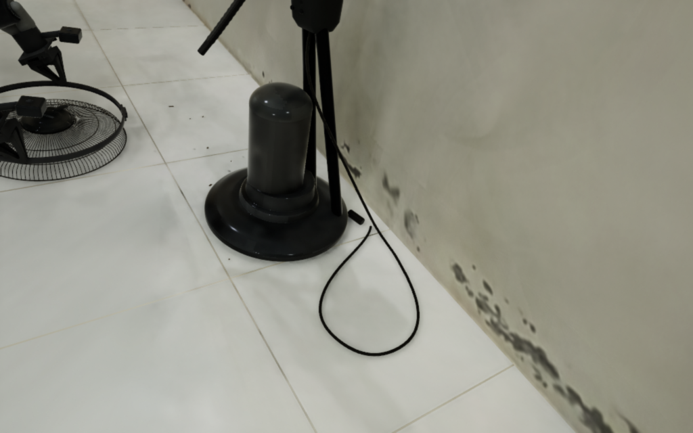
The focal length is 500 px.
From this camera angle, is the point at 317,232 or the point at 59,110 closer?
the point at 317,232

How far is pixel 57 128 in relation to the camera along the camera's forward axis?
3.632ft

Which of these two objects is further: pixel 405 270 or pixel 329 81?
pixel 405 270

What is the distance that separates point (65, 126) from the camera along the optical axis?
1123mm

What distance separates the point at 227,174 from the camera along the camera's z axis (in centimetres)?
115.2

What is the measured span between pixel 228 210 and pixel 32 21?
2.108 feet

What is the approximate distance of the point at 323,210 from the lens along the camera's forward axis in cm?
107.7

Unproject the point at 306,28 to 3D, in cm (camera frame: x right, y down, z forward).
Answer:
(-6.9, -32.6, 86.9)

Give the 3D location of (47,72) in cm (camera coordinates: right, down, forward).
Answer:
(-72.5, -34.9, 121.5)

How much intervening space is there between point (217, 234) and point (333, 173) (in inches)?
10.38

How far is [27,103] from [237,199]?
42.1 centimetres

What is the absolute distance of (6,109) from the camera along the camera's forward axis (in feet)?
3.052

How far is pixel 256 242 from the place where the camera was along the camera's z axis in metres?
0.987

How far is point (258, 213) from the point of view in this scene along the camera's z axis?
101.7 cm

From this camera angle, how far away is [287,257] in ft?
3.247

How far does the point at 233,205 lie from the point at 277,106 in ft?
0.845

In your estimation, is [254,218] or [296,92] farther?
[254,218]

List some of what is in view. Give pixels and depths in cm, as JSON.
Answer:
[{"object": "black power cord", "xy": [333, 275], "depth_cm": 99.2}, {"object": "black ring", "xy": [5, 89], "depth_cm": 118.7}]
